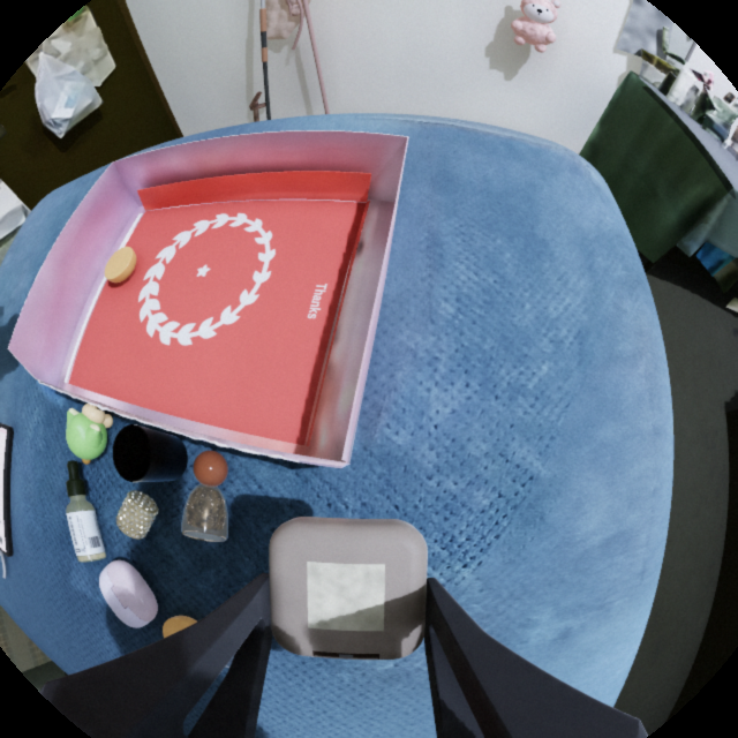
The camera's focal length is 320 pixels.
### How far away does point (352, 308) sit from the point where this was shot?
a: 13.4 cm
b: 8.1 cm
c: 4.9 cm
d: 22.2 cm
d

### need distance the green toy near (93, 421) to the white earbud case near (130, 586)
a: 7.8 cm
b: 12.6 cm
b

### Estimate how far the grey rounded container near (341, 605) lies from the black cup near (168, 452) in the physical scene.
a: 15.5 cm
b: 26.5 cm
a

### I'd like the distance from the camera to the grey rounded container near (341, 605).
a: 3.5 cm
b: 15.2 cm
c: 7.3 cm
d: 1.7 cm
c

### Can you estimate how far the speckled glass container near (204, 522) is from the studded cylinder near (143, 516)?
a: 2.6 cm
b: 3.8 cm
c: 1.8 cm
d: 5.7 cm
d

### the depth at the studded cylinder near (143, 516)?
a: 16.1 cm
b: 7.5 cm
a

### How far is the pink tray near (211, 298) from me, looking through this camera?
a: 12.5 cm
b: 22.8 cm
b

